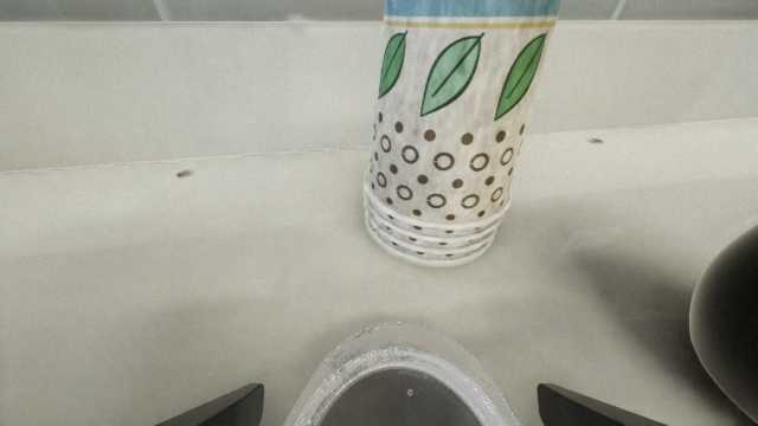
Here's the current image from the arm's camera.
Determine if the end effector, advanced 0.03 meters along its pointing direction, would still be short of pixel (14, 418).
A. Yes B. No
B

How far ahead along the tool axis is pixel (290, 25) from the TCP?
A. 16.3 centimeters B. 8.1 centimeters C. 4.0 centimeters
B

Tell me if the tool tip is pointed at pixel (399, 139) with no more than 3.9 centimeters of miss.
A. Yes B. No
B

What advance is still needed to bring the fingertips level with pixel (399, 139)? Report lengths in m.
0.017 meters.

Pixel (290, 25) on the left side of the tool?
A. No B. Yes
B

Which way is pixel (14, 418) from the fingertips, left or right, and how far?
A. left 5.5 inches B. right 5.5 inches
A

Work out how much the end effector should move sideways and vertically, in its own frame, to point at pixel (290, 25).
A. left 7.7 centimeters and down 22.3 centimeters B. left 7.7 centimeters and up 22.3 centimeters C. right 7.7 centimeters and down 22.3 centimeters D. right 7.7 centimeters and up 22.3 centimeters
B

